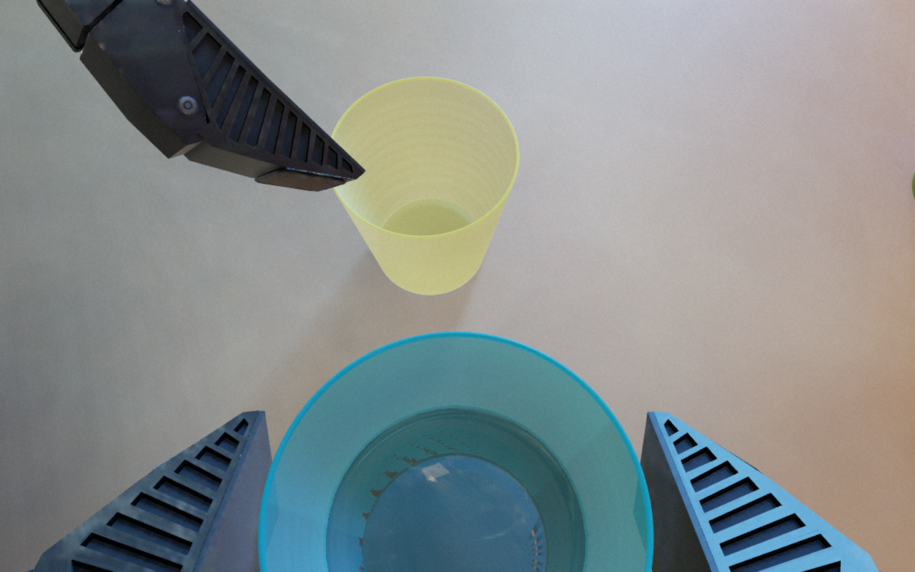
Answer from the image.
The yellow plastic cup at pixel 405,126: how far in front of the fingers, along the direction the hand points (meters)? 0.196
In the photo, does the yellow plastic cup at pixel 405,126 appear to the left of the hand? Answer yes or no. Yes.
End effector frame, image vertical: up or down toward the yellow plastic cup at pixel 405,126? up
